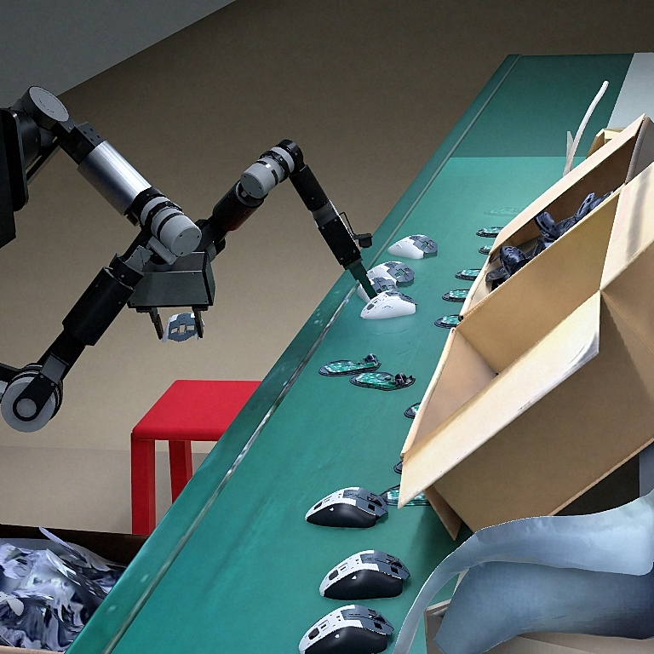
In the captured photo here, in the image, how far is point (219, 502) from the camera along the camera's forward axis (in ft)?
8.29

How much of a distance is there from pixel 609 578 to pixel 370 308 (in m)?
1.82

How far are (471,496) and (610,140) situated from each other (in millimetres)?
1097

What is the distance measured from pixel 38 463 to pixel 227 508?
224.0 centimetres

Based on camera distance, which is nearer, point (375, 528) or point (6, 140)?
point (375, 528)

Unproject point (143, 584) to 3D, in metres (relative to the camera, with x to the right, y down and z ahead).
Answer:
(-0.244, 0.343, 2.279)

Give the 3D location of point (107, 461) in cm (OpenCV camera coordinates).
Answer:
(-59.4, 36.3, 463.7)

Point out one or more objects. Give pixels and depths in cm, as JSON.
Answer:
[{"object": "computer mouse", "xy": [375, 571], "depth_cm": 221.3}]

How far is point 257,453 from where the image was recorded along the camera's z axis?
2696 mm

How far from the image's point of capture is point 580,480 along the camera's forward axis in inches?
89.03

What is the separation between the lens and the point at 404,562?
7.565 ft

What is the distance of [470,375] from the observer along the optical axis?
268.1cm

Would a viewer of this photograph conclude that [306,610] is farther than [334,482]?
No

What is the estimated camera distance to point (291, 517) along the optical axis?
246.4cm

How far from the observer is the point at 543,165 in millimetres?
4380

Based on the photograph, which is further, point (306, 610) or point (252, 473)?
point (252, 473)

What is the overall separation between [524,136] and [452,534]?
99.80 inches

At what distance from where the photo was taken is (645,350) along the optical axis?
218.2cm
